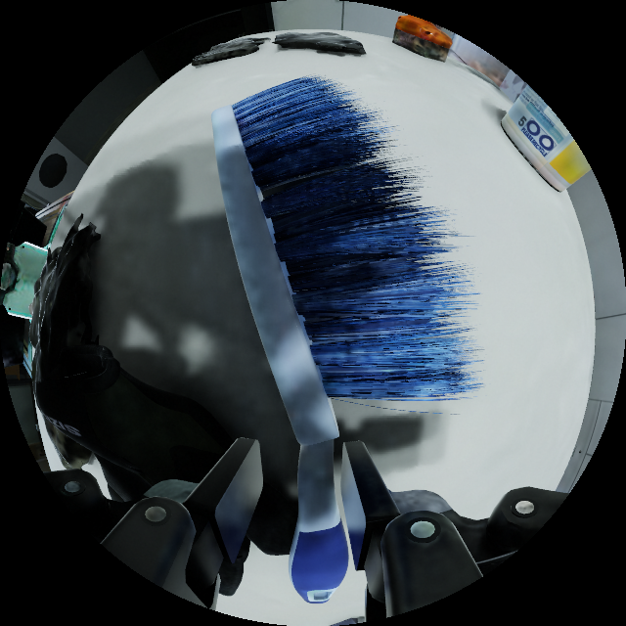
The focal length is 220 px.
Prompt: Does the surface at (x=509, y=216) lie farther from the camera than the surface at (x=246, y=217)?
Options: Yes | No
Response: Yes

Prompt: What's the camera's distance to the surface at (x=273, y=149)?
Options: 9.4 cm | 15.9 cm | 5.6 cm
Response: 5.6 cm

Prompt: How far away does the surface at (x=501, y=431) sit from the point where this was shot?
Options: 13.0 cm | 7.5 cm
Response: 7.5 cm

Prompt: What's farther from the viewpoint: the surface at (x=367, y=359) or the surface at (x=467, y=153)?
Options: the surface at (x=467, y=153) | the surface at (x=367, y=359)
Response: the surface at (x=467, y=153)

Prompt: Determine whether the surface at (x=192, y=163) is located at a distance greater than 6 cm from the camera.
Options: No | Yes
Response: Yes

